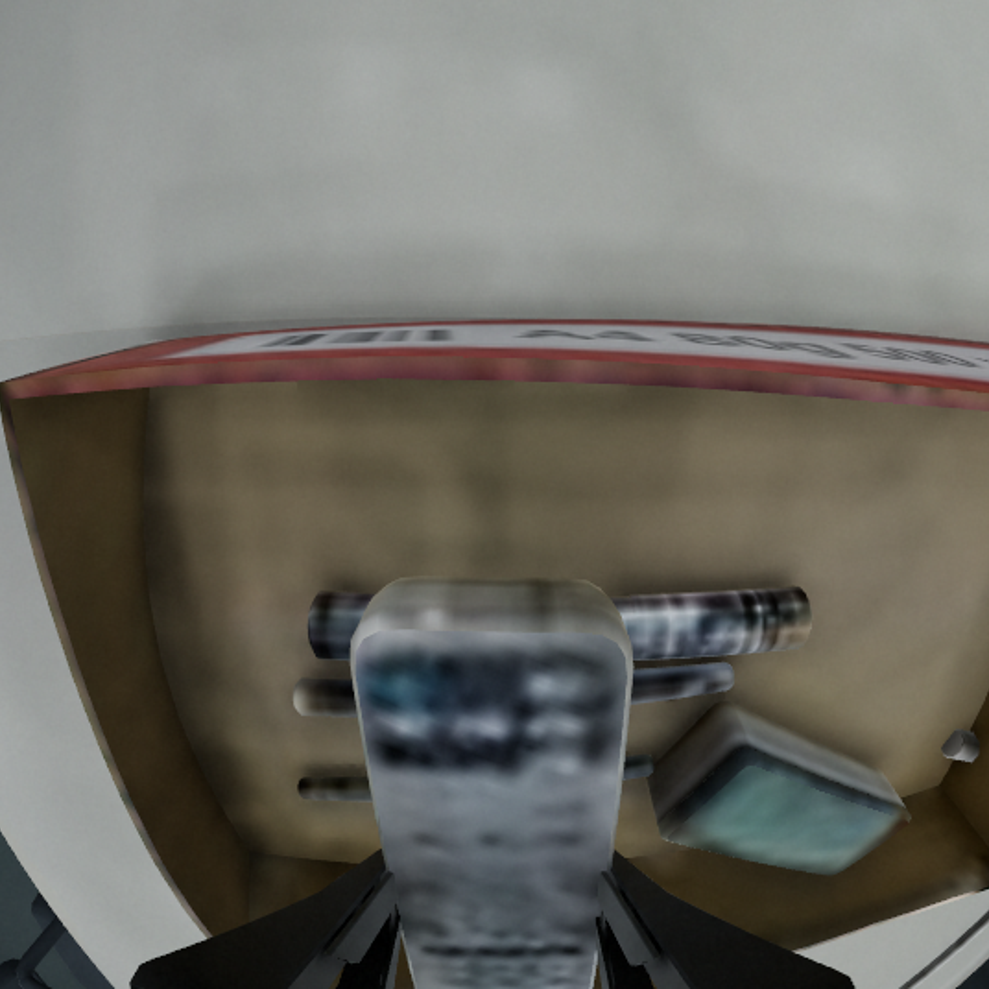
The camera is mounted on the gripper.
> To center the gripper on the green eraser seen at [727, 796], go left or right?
right
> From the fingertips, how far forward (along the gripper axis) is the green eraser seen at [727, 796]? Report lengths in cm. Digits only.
4.6
